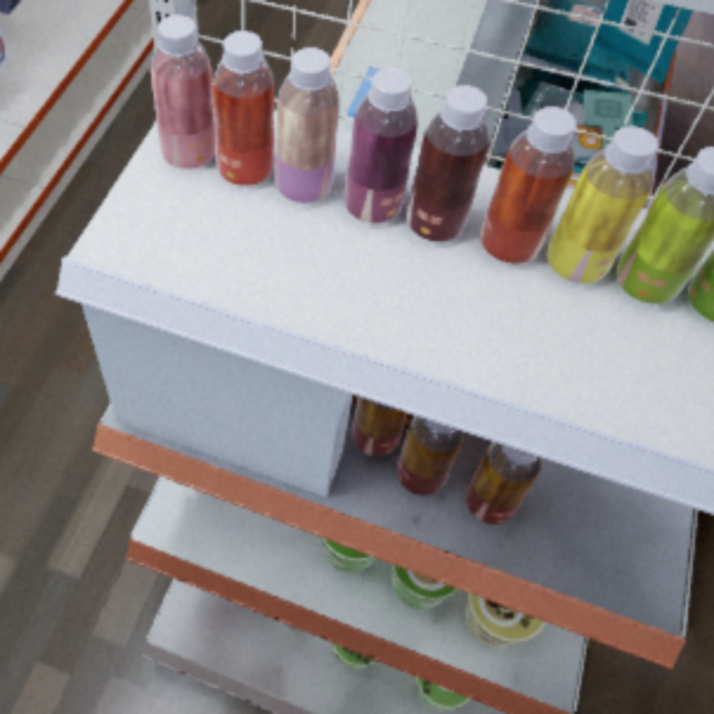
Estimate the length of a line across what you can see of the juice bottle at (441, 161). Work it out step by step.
Actual size ~ 6.1 cm
Edges: (418, 155), (481, 171)
Size in pixels = sqrt((481 - 418)**2 + (171 - 155)**2) = 65 px
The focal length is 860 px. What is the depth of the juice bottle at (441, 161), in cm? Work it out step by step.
Depth = focal length * actual size / size in pixels = 860 * 6.1 / 65 = 80.7 cm
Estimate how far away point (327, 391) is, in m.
0.875
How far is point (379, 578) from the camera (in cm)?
143.1
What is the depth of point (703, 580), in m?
2.051
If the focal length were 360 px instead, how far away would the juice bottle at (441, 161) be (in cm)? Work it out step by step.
Depth = focal length * actual size / size in pixels = 360 * 6.1 / 65 = 33.8 cm
